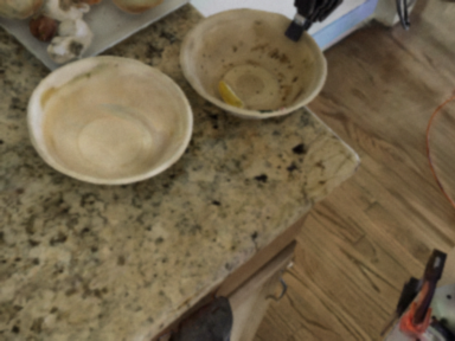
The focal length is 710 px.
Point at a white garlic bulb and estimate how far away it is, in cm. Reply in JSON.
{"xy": [76, 44], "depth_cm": 98.0}
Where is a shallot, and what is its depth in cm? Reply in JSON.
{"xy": [47, 27], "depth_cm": 99.3}
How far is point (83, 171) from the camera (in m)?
0.921
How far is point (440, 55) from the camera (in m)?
2.584
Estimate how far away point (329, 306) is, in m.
1.917
